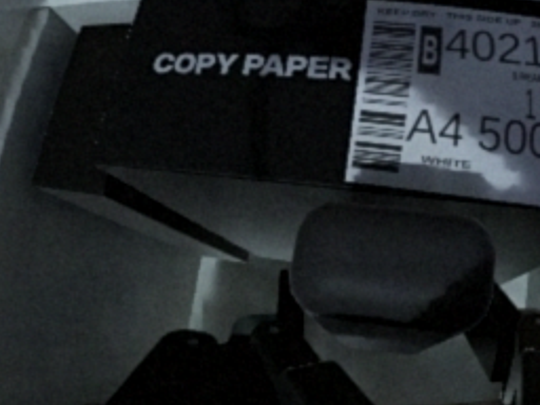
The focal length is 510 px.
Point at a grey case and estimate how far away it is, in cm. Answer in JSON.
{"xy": [422, 302], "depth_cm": 11.1}
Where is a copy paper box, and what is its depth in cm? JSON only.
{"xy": [420, 70], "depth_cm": 19.0}
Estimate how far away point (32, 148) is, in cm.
26.2
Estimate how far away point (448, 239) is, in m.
0.114
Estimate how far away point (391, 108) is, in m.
0.189
